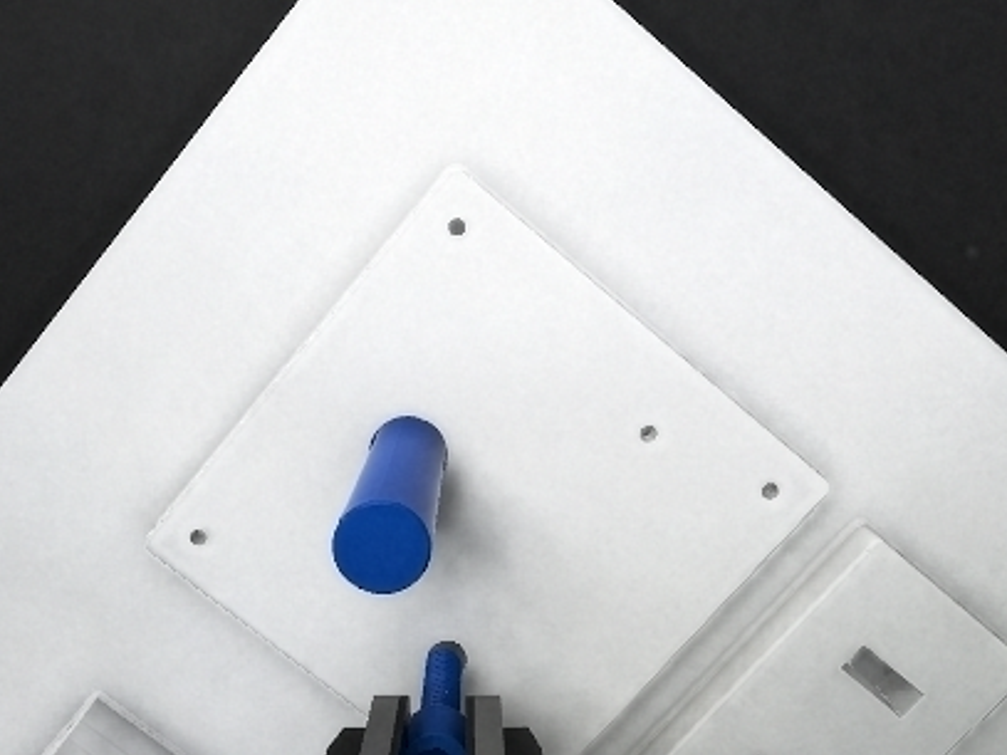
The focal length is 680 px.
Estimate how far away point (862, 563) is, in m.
0.152
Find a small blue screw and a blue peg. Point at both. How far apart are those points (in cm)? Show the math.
Small blue screw: at (441, 716), depth ≈ 12.9 cm
Blue peg: at (404, 471), depth ≈ 12.1 cm
Offset across the image ≈ 4.9 cm
Depth offset = 12.9 - 12.1 = 0.8 cm
Distance = √(offset across the image² + depth offset²) = √(4.9² + 0.8²) = 5.0 cm
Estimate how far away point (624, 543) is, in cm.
15.2
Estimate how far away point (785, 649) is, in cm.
15.5
